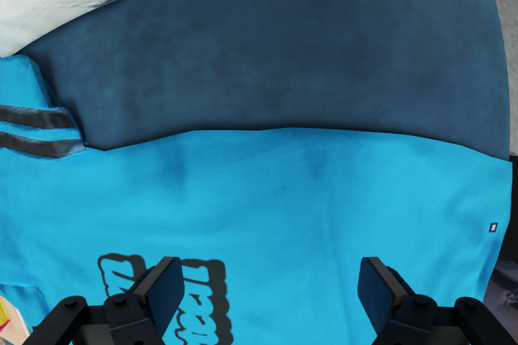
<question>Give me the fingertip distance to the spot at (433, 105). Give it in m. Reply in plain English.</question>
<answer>Straight-line range from the fingertips to the spot at (433, 105): 0.174 m.</answer>
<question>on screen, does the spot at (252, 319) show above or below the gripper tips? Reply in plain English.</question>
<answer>In the 2D image, the spot at (252, 319) is below the gripper tips.</answer>
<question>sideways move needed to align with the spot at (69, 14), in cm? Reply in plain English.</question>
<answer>The off-center distance of the spot at (69, 14) from the gripper centerline is 17.4 cm left.</answer>
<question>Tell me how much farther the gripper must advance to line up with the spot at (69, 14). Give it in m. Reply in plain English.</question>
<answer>Along the tool axis, the spot at (69, 14) sits beyond the tool tip by 0.061 m.</answer>
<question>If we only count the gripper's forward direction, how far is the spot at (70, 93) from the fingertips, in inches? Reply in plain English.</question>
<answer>Along the gripper's pointing direction, the spot at (70, 93) lies ahead of the fingertips by 2.9 in.</answer>
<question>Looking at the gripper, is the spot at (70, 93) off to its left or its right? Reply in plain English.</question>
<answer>To reach the spot at (70, 93), the hand has to go left.</answer>
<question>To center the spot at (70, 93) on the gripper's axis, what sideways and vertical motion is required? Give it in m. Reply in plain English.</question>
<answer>The in-plane displacement from the gripper axis to the spot at (70, 93) amounts to 0.175 m left and 0.114 m up.</answer>
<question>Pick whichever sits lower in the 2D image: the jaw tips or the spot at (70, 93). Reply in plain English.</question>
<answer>In the 2D image, the jaw tips appear lower than the spot at (70, 93).</answer>
